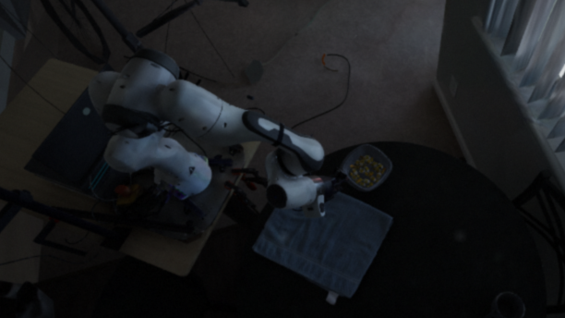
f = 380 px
1. between the blue towel at pixel x=336, y=264 and the point at x=182, y=302 which is further from camera
The more distant is the point at x=182, y=302.
2. Please determine how far apart the blue towel at pixel x=336, y=264 and the point at x=367, y=96 are. Report lengths in m.
I'd say 1.47m.
3. Is the point at x=367, y=96 in front of the point at x=325, y=294, as seen from the camera?
no
4. From the camera, how far is the point at x=34, y=214 in m?
Roughly 1.76m.
5. What distance separates the point at x=505, y=286 from the camera in m?
Approximately 1.14m.
6. How far does the camera sit from the point at x=283, y=215 in m?
That's 1.47m.
7. How far is the point at x=355, y=125 from where the picture was taken in m?
2.44m, roughly.
